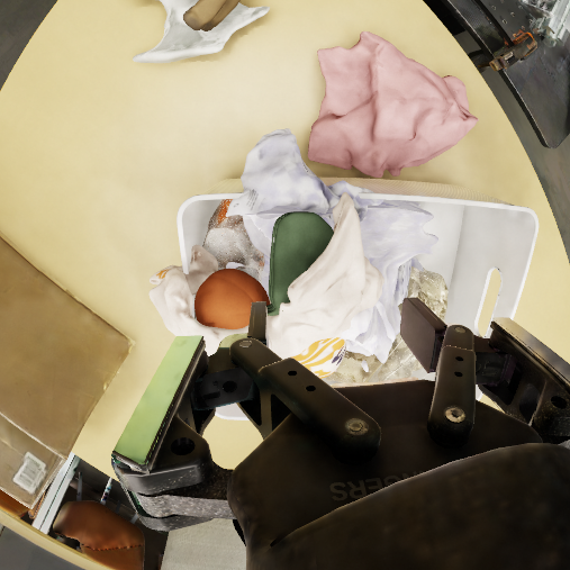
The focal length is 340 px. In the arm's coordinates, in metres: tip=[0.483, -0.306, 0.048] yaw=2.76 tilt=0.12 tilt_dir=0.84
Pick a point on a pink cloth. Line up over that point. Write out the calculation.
Pink cloth: at (413, 114)
Where the gripper would land: (314, 236)
Gap right in the image ≈ 0.122 m
Gap up in the image ≈ 0.109 m
Image right, in the arm's axes = (cos(yaw), sin(yaw)) = (cos(2.76), sin(2.76)) = (-0.928, 0.372)
Image up, in the arm's axes = (-sin(yaw), cos(yaw)) = (-0.372, -0.928)
Move = gap right · image right + gap up · image up = 0.122 · (-0.928, 0.372) + 0.109 · (-0.372, -0.928) = (-0.154, -0.056) m
New position = tip + move = (0.483, -0.306) + (-0.154, -0.056) = (0.329, -0.362) m
Distance to move = √((-0.154)² + (-0.056)²) = 0.164 m
Lined up before the move (within 0.02 m)? 0.164 ≥ 0.02, so no
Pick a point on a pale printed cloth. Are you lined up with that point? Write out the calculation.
Pale printed cloth: at (320, 307)
Where the gripper would land: (314, 236)
Gap right in the image ≈ 0.005 m
Gap up in the image ≈ -0.058 m
Image right, in the arm's axes = (cos(yaw), sin(yaw)) = (cos(2.76), sin(2.76)) = (-0.928, 0.372)
Image up, in the arm's axes = (-sin(yaw), cos(yaw)) = (-0.372, -0.928)
Move = gap right · image right + gap up · image up = 0.005 · (-0.928, 0.372) + (-0.058) · (-0.372, -0.928) = (0.017, 0.056) m
New position = tip + move = (0.483, -0.306) + (0.017, 0.056) = (0.500, -0.250) m
Distance to move = √(0.017² + 0.056²) = 0.059 m
Lined up (within 0.02 m)? 0.059 ≥ 0.02, so no
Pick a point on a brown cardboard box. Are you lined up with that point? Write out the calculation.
Brown cardboard box: at (45, 362)
Where the gripper would land: (314, 236)
Gap right in the image ≈ -0.373 m
Gap up in the image ≈ -0.179 m
Image right, in the arm's axes = (cos(yaw), sin(yaw)) = (cos(2.76), sin(2.76)) = (-0.928, 0.372)
Image up, in the arm's axes = (-sin(yaw), cos(yaw)) = (-0.372, -0.928)
Move = gap right · image right + gap up · image up = -0.373 · (-0.928, 0.372) + (-0.179) · (-0.372, -0.928) = (0.413, 0.027) m
New position = tip + move = (0.483, -0.306) + (0.413, 0.027) = (0.896, -0.279) m
Distance to move = √(0.413² + 0.027²) = 0.414 m
Lined up (within 0.02 m)? 0.414 ≥ 0.02, so no
